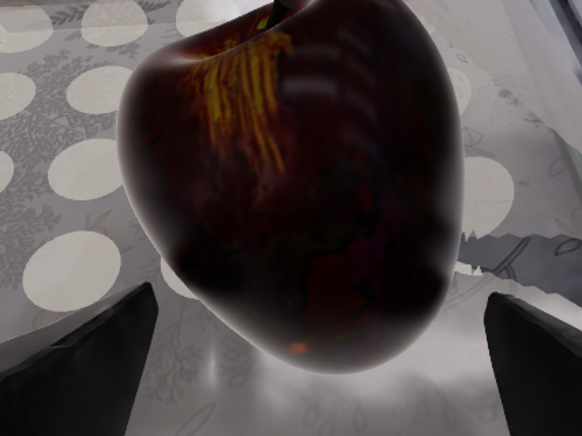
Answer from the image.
Along the camera's viewing axis, the point at <270, 149> is 3.8 inches out.
Going straight from the dark red fruit @ <318, 139> to the point at <258, 312> covers 1.4 inches.
Measured from the camera, the point at <121, 156> is 4.6 inches away.
In this image, the depth of the dark red fruit @ <318, 139> is roughly 3.8 inches.
Between the point at <575, 394> and the point at <488, 320>, the lens is nearest to the point at <575, 394>.
Relative to the camera, the point at <367, 330> sits at a depth of 4.4 inches.
The point at <90, 386> appears at a camera distance of 4.5 inches.
